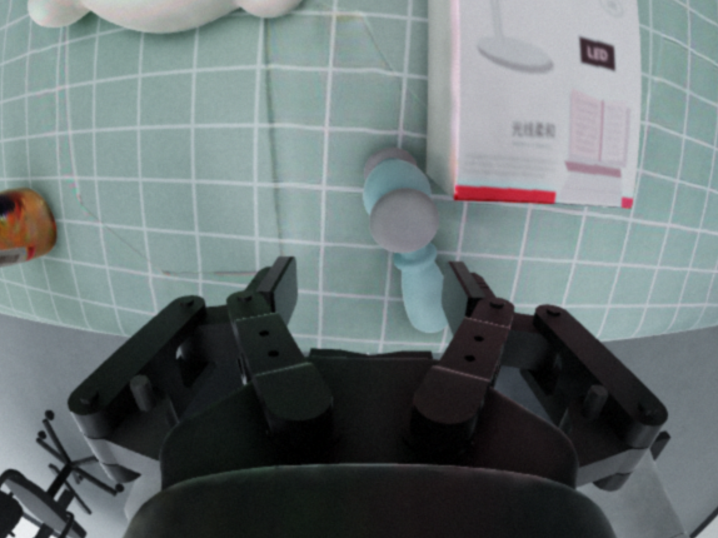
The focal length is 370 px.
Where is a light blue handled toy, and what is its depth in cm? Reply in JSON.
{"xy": [395, 218], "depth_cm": 16.7}
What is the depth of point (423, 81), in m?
0.215
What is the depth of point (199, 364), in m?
0.105
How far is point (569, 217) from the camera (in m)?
0.243
